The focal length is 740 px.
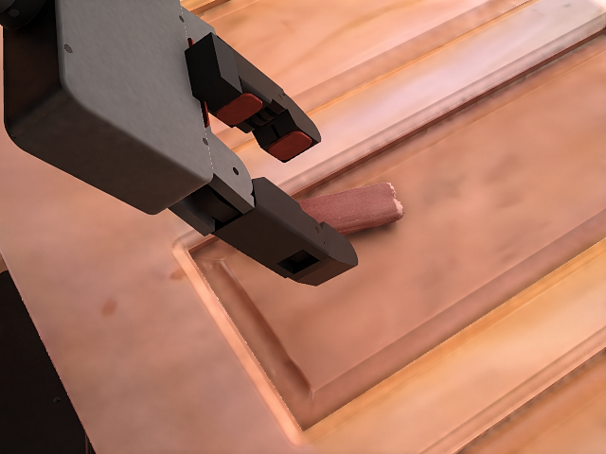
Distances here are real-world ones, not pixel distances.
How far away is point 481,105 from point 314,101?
0.555 ft

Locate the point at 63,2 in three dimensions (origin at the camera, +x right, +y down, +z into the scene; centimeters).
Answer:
(-12.4, -11.6, 38.3)

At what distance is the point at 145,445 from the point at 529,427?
0.295 meters

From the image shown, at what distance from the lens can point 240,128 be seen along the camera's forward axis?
2.009 ft

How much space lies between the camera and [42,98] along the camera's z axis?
0.357 meters

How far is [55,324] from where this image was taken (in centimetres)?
61.3

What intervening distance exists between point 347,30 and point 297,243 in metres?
0.370

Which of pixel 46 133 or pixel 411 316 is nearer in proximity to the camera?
pixel 46 133

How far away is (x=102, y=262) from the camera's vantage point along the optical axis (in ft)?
2.114

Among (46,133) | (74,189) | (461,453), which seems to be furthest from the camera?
(74,189)

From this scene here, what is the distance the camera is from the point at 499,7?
0.827 meters

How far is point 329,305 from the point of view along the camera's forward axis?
0.629 meters

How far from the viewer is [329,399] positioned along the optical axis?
1.935 ft

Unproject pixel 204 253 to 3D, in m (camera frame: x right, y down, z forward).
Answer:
(-0.088, 0.024, 0.665)

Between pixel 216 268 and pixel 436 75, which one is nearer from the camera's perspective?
pixel 216 268

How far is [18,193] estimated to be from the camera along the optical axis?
2.249 ft

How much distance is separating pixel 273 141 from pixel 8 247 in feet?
0.832

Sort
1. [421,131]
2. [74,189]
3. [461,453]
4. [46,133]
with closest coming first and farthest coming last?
[46,133], [461,453], [74,189], [421,131]

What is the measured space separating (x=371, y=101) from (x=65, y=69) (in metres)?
0.426

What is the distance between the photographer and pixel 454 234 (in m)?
0.664

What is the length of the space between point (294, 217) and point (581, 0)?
0.490 m

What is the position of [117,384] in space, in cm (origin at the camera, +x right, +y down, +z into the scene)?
(-14.6, 12.4, 58.4)

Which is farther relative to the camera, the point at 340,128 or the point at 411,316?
the point at 340,128
